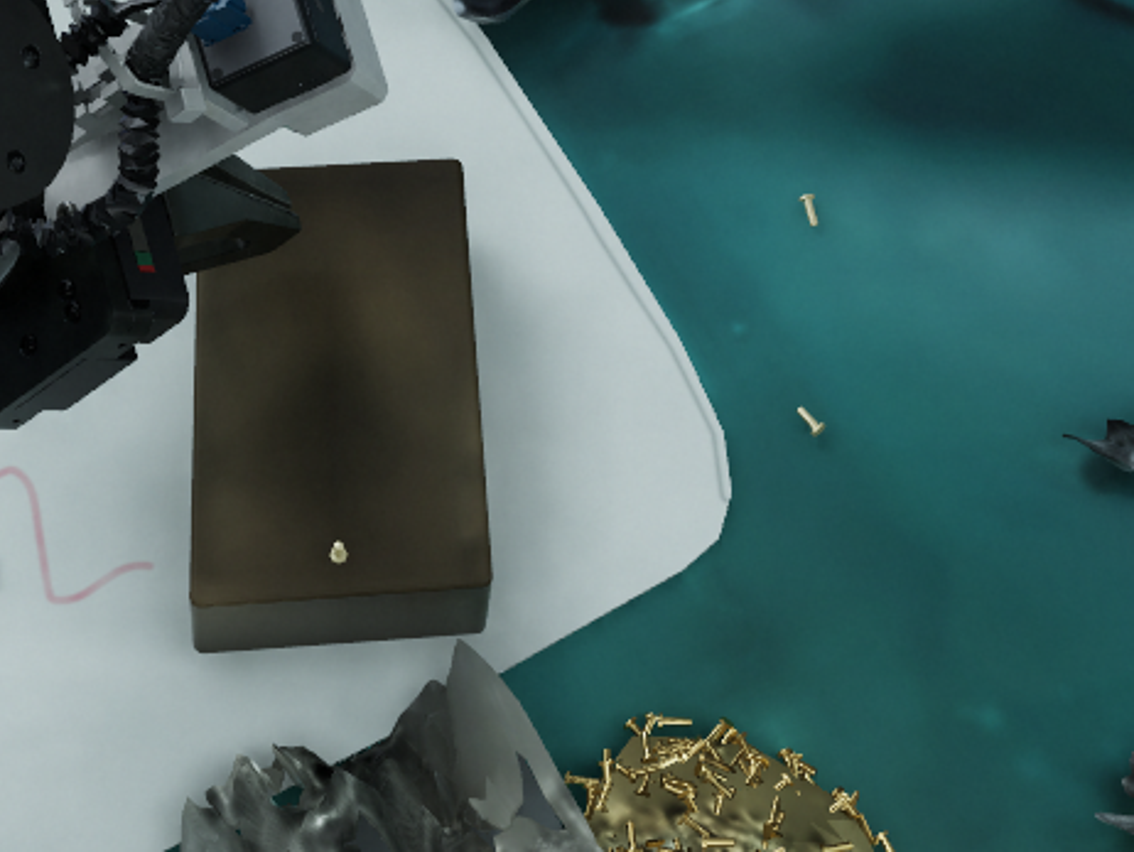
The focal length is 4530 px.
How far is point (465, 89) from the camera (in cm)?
130.4
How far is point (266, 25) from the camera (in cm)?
108.0
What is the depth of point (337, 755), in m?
1.236
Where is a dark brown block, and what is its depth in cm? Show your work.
Location: (379, 364)
Edge pixels: (310, 164), (345, 643)
Apparent size = √((345 − 310)² + (643 − 164)²) = 480 px
Real size ≈ 13.1 cm
Distance = focal length × real size / apparent size = 4530 × 13.1 / 480 = 123.6 cm
